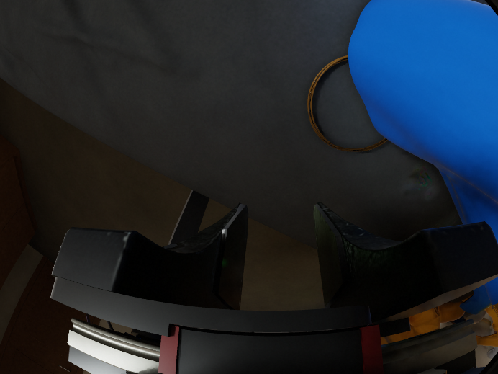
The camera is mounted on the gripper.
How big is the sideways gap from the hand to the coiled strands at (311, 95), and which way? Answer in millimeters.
right 39 mm

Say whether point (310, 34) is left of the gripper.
no

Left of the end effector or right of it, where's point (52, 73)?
left

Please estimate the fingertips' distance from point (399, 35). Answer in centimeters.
16.6 cm

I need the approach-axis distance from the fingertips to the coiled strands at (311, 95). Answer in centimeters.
14.7 cm

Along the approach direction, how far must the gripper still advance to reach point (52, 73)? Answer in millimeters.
184 mm

